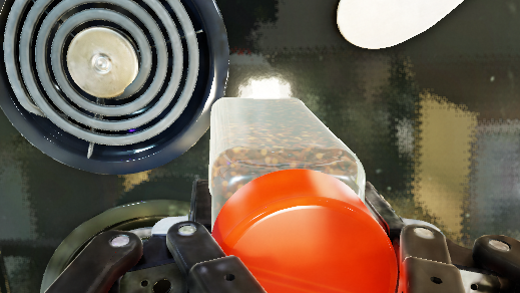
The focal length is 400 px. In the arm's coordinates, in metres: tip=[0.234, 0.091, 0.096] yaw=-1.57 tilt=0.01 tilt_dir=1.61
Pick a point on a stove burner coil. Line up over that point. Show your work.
Stove burner coil: at (120, 75)
Where the gripper would land: (258, 134)
Offset right in the picture ≈ -0.100 m
Offset up in the picture ≈ 0.027 m
Picture right, in the arm's axes = (cos(yaw), sin(yaw)) = (cos(-1.57), sin(-1.57)) = (0.001, -1.000)
Picture up, in the arm's axes = (-sin(yaw), cos(yaw)) = (1.000, 0.001)
Move = offset right × picture right + offset up × picture up = -0.100 × (0.001, -1.000) + 0.027 × (1.000, 0.001) = (0.027, 0.100) m
New position = tip + move = (0.234, 0.091) + (0.027, 0.100) = (0.261, 0.191) m
Length of the move = √(0.027² + 0.100²) = 0.104 m
Lined up before the move (within 0.02 m)? 0.104 ≥ 0.02, so no
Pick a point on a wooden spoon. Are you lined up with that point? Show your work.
Wooden spoon: at (396, 1)
Where the gripper would land: (258, 134)
Offset right in the picture ≈ 0.102 m
Offset up in the picture ≈ 0.084 m
Picture right, in the arm's axes = (cos(yaw), sin(yaw)) = (cos(-1.57), sin(-1.57)) = (0.001, -1.000)
Picture up, in the arm's axes = (-sin(yaw), cos(yaw)) = (1.000, 0.001)
Move = offset right × picture right + offset up × picture up = 0.102 × (0.001, -1.000) + 0.084 × (1.000, 0.001) = (0.084, -0.102) m
New position = tip + move = (0.234, 0.091) + (0.084, -0.102) = (0.318, -0.011) m
Length of the move = √(0.084² + (-0.102)²) = 0.132 m
Lined up (within 0.02 m)? 0.132 ≥ 0.02, so no
